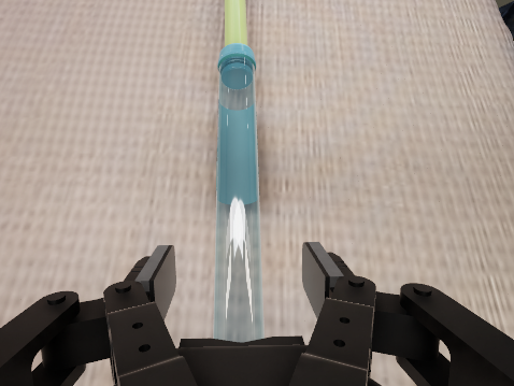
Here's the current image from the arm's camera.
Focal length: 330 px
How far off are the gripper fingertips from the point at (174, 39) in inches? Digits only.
9.0

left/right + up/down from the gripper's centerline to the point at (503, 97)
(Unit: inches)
8.5 right, then 3.3 up

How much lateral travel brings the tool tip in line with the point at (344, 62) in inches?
3.6 right

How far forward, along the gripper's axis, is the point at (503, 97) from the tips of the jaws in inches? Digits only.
5.3

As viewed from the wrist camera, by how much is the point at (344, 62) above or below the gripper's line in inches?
4.5 up

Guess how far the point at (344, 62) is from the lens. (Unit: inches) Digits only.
11.3

